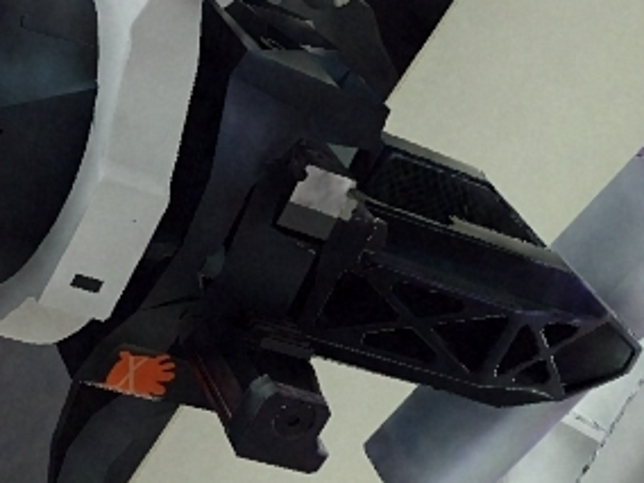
**Question:** How far back from the lens is the marker at (631,248)? Tell me briefly.
**Answer:** Approximately 32.7 centimeters.

**Question:** how far away is the spot at (248,10) from the camera in this shot
Tell me briefly.
**Answer:** Its depth is about 28.9 centimeters.

**Question:** Which sits further from the lens, the spot at (125,425) or the spot at (379,382)? Tell me briefly.
**Answer:** That would be the spot at (125,425).

**Question:** Range to the spot at (504,214)? Tell me briefly.
**Answer:** Somewhere near 33.9 centimeters.

**Question:** Which is closer to the camera if you compare the spot at (123,400) and the spot at (397,98)? Tell me briefly.
**Answer:** The spot at (397,98) is nearer.

**Question:** Measure the spot at (397,98) to the marker at (631,248), straight line. Tell me briefly.
**Answer:** It comes to 18.3 centimeters.

**Question:** How far away does the spot at (463,352) sit from the point where this was shot? Tell me briefly.
**Answer:** The depth is 30.6 centimeters.

